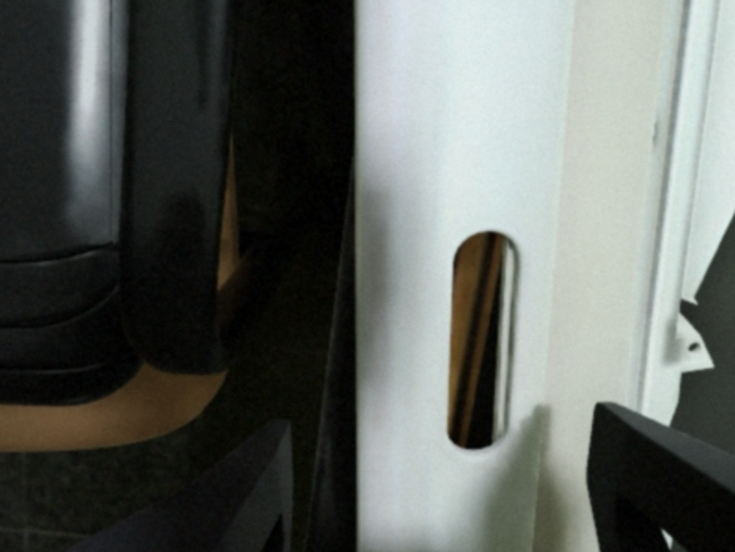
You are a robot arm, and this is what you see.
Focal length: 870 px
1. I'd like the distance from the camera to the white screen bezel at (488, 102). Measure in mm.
131mm
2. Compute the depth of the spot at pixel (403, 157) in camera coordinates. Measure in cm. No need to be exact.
13cm
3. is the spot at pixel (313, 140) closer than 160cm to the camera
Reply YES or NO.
YES
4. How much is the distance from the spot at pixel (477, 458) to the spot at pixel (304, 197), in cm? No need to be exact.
53cm
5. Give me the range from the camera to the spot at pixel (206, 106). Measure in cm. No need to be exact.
24cm
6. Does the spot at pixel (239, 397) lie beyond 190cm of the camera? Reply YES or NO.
NO
